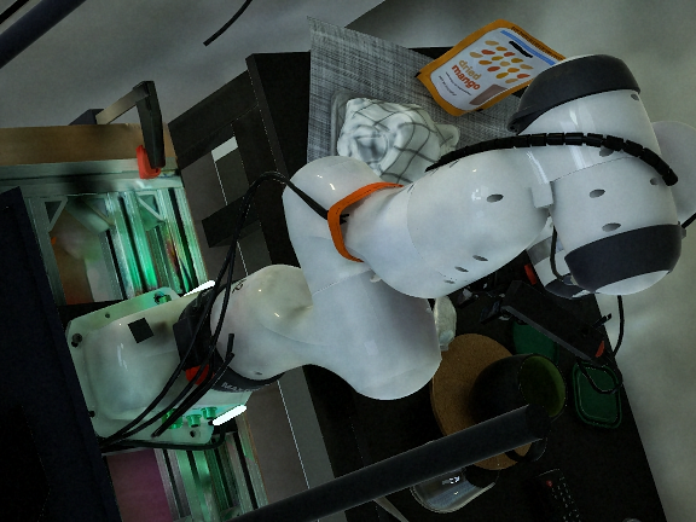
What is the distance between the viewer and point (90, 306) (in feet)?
7.079

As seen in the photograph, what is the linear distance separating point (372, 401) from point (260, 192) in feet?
1.048

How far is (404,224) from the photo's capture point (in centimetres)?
178.8

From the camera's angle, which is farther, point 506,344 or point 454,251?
point 506,344

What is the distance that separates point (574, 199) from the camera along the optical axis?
5.585 ft

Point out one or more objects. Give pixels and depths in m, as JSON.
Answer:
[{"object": "black remote control", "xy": [551, 485], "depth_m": 2.557}]

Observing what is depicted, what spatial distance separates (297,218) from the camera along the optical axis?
6.377 ft

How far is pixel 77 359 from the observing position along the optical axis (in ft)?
6.944

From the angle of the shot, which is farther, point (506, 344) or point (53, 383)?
point (506, 344)

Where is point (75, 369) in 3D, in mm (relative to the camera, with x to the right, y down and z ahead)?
(-284, 113, 2017)

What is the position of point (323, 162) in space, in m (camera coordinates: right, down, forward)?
(-0.025, -0.099, 1.952)

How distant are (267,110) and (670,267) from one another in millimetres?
892

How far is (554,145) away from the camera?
1.712m

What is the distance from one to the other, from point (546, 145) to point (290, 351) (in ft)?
1.377

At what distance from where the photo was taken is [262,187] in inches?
99.57

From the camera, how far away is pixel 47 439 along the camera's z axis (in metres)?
1.971

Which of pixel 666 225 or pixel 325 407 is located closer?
pixel 666 225

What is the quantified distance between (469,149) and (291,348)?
0.344 metres
